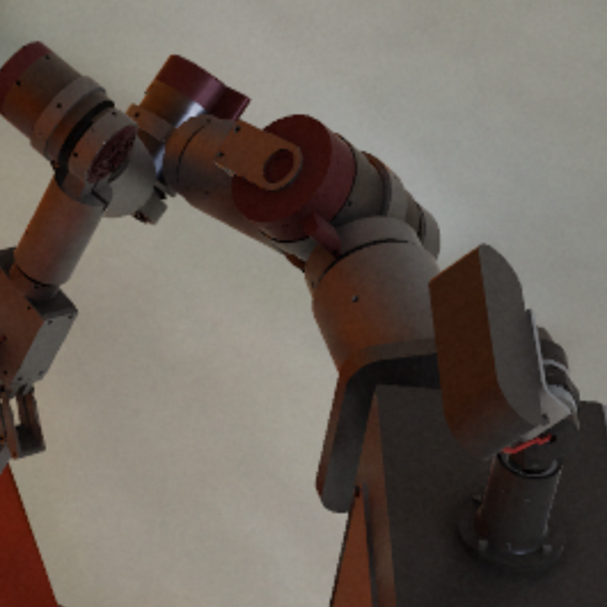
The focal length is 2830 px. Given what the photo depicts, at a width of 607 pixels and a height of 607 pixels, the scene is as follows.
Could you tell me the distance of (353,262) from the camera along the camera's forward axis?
2121 millimetres

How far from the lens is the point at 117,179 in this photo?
2.302 metres

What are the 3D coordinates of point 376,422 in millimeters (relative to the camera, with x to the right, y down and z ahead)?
(49, 81, 1925)

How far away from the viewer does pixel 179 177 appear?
2391 mm

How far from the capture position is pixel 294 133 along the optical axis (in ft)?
7.111

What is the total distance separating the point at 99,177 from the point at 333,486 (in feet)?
1.066

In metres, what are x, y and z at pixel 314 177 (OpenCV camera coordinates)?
(0.009, -0.095, 2.134)

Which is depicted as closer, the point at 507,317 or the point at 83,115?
the point at 507,317

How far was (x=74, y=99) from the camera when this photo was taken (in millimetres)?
2188

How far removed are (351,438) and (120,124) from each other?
32.7 centimetres

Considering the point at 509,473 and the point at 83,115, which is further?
the point at 83,115

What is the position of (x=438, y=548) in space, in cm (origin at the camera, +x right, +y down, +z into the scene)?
(8.6, 15.7, 182.9)

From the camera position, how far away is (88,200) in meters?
2.223

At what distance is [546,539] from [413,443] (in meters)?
0.120

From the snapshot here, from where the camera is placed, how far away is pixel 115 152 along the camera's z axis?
7.266 feet

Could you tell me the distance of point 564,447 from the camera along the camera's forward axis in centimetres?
175.3

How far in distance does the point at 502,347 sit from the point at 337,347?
40.3cm

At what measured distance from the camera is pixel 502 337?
5.654 ft

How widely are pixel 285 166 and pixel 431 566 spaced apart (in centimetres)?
44.8

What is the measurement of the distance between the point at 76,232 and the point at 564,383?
0.596 metres
